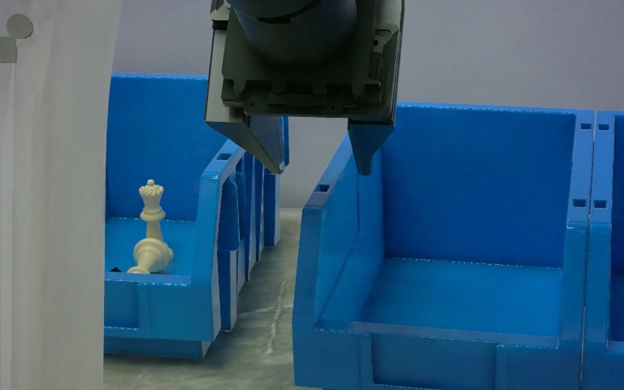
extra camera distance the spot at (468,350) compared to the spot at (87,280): 41cm.
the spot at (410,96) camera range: 104cm.
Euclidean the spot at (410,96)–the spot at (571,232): 35cm.
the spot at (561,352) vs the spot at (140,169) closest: The spot at (561,352).
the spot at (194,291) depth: 78cm.
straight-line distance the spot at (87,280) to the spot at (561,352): 44cm.
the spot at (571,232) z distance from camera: 71cm.
